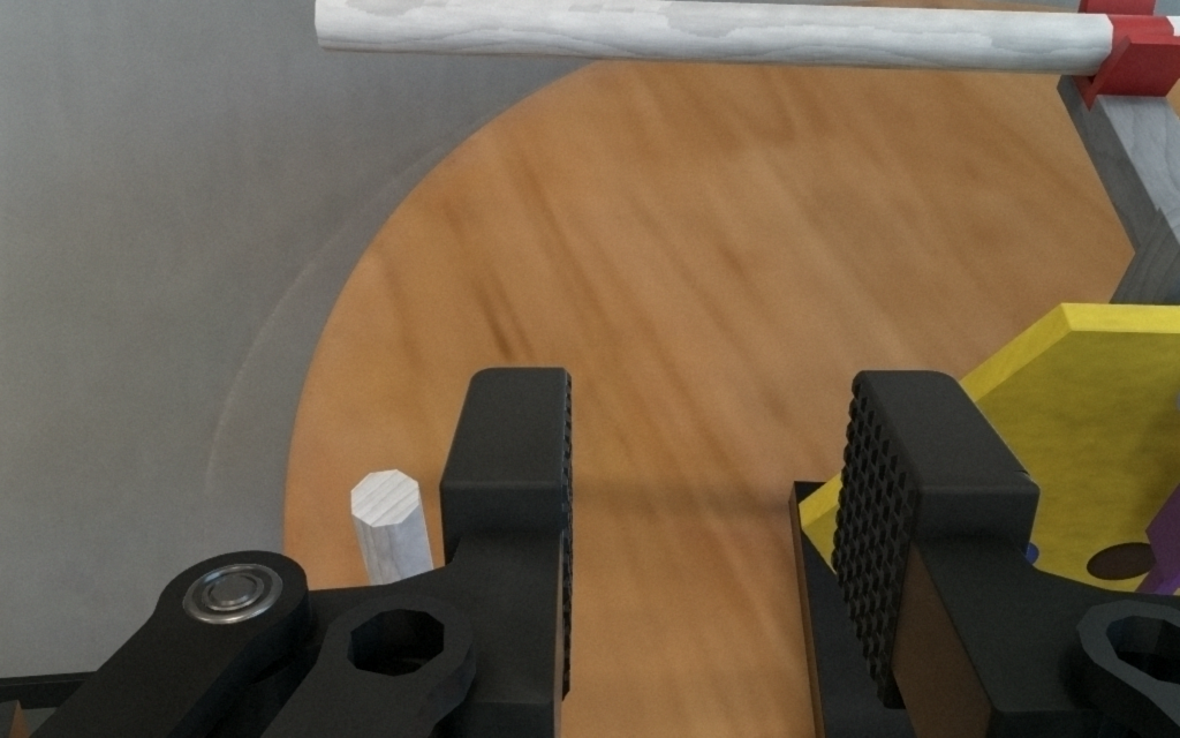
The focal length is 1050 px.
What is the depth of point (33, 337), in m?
0.72
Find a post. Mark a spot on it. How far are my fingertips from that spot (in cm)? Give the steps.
Where the fingertips would meet: pixel (708, 482), depth ≈ 8.2 cm
Post: pixel (392, 560), depth ≈ 25.5 cm
Forward = object depth − fingertip depth = 25.5 − 8.2 = 17.3 cm
Right of the fingertips ≈ -5.8 cm
Down from the fingertips ≈ 3.8 cm
Distance = √(forward² + right² + down²) = √(17.3² + (-5.8)² + 3.8²) = 18.6 cm
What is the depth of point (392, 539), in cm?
24.9
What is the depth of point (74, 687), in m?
1.07
